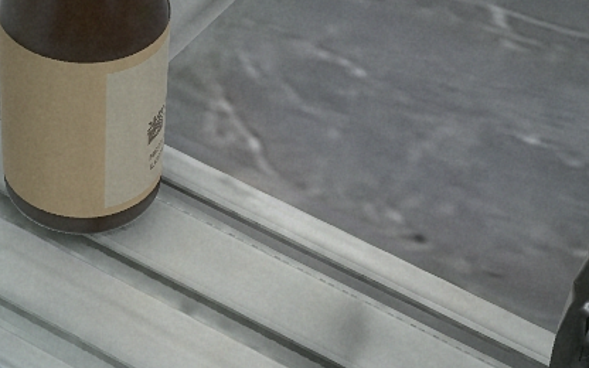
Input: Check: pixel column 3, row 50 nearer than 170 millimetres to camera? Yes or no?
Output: no
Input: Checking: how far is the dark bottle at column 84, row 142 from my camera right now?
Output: Roughly 411 millimetres from the viewpoint.
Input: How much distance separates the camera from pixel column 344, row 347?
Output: Pixel column 344, row 347 sits about 419 millimetres away.
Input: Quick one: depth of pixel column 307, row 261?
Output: That's 447 millimetres.
